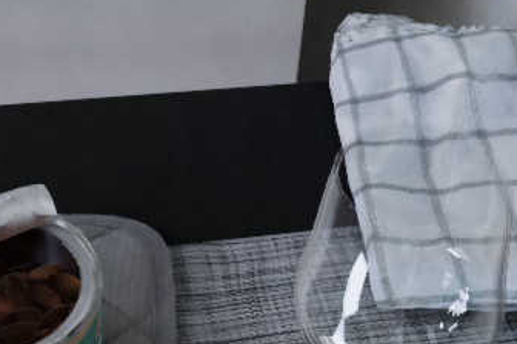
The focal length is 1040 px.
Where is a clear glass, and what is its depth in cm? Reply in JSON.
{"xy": [390, 257], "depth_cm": 39.0}
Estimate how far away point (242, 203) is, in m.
0.555
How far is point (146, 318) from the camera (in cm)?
47.3
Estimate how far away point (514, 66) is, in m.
0.616
